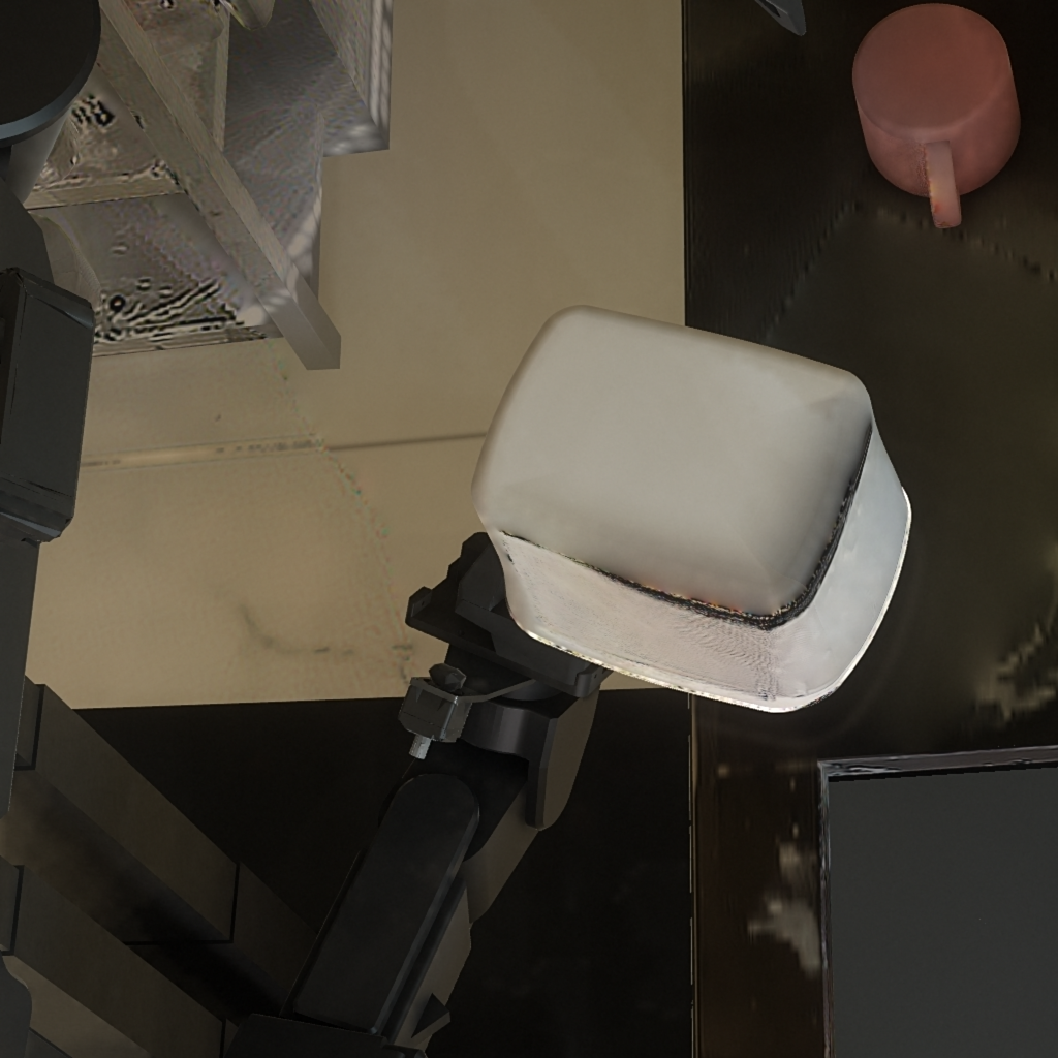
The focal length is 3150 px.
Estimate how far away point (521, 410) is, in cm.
140.2
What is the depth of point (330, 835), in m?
2.219
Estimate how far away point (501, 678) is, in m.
1.526
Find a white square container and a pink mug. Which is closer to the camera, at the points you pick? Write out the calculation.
White square container: pixel (740, 487), depth ≈ 136.6 cm
Pink mug: pixel (952, 104), depth ≈ 151.3 cm
Compare the depths: 136.6 < 151.3
Closer to the camera: white square container
